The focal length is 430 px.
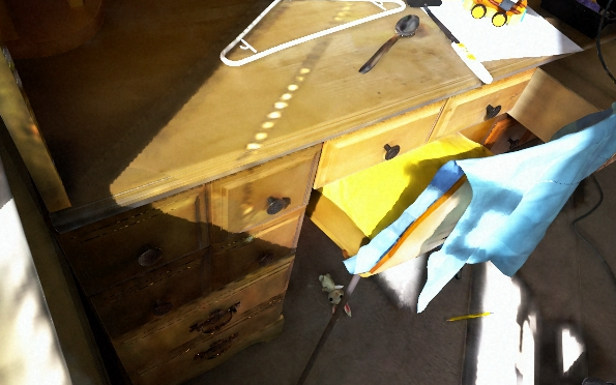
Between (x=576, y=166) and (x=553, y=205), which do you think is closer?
(x=576, y=166)

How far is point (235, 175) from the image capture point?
0.570m

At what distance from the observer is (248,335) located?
3.407ft

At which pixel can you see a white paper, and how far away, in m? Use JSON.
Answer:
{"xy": [516, 45], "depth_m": 0.826}

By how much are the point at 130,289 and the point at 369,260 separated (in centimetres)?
42.0

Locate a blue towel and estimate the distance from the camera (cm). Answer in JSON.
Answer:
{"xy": [607, 134], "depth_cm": 61.2}

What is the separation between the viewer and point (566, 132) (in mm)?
826

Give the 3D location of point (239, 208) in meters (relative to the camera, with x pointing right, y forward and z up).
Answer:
(-0.098, 0.619, -0.023)

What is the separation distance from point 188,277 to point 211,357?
35.7 centimetres

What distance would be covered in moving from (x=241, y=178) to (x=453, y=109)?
42.6cm

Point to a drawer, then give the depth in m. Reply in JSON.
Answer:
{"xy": [226, 307], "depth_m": 0.846}

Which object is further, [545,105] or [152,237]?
[545,105]

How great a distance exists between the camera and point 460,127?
2.779 ft

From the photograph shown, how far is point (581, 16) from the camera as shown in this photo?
0.888m

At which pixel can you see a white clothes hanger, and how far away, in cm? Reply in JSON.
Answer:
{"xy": [224, 59], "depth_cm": 65.0}

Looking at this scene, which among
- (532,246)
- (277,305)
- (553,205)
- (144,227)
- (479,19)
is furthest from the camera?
(277,305)

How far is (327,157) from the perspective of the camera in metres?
0.665

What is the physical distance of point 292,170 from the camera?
2.047 feet

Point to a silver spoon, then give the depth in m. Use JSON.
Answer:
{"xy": [411, 25], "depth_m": 0.798}

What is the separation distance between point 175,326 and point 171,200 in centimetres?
34.4

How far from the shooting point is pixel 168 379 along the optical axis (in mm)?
941

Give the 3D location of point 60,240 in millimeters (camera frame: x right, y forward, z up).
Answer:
(-274, 482, -53)
